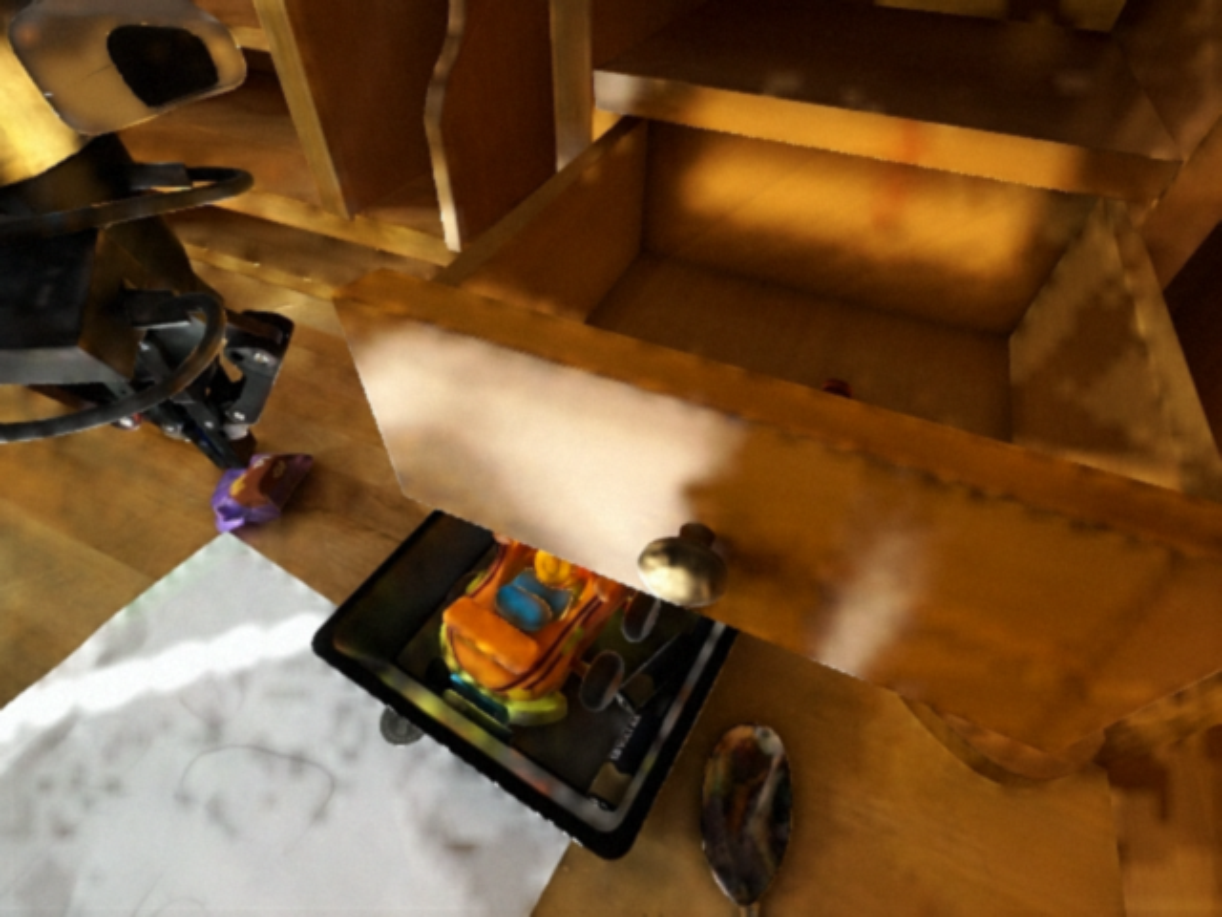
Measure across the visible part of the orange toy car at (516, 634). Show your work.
Physical size ~ 9.3 cm
Endpoints: (445, 606), (622, 677)
Size in the image = sqrt((622 - 445)**2 + (677 - 606)**2) = 191 px
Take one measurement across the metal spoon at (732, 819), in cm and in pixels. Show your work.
Physical size ~ 4.1 cm
Endpoints: (701, 819), (792, 819)
Size in the image = 792 - 701 = 91 px
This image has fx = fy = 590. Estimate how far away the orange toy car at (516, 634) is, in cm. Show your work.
Distance from the camera = focal length * physical size / size in the image = 590 * 9.3 / 191 = 28.7 cm
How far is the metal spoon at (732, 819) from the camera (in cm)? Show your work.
Distance from the camera = focal length * physical size / size in the image = 590 * 4.1 / 91 = 26.6 cm
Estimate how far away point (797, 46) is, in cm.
25.3
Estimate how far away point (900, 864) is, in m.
0.268
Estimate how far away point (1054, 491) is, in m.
0.106
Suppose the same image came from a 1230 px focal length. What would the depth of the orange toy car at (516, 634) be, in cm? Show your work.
Distance from the camera = focal length * physical size / size in the image = 1230 * 9.3 / 191 = 59.9 cm
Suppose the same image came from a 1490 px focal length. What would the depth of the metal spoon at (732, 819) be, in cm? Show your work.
Distance from the camera = focal length * physical size / size in the image = 1490 * 4.1 / 91 = 67.1 cm
